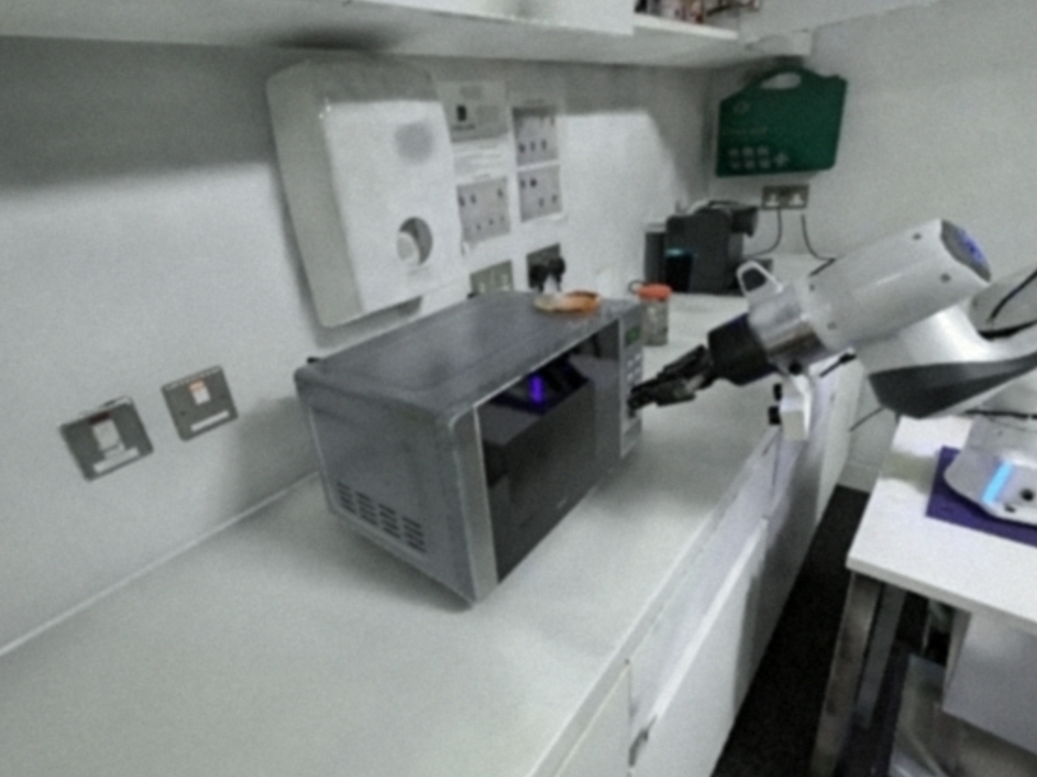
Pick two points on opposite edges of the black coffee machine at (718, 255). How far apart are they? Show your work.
Real size ~ 26.6 cm
Opposite edges: (718, 204), (718, 295)
Apparent size = 295 - 204 = 91 px
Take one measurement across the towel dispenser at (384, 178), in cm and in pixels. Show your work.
Real size ~ 26.6 cm
Opposite edges: (288, 200), (452, 164)
Apparent size = sqrt((452 - 288)**2 + (200 - 164)**2) = 168 px
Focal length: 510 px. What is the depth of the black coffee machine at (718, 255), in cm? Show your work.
Depth = focal length * real size / apparent size = 510 * 26.6 / 91 = 149.1 cm
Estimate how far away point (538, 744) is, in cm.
45.6
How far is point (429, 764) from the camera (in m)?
0.451
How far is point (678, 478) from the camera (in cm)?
77.6
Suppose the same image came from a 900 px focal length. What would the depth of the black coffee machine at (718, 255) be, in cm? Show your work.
Depth = focal length * real size / apparent size = 900 * 26.6 / 91 = 263.1 cm
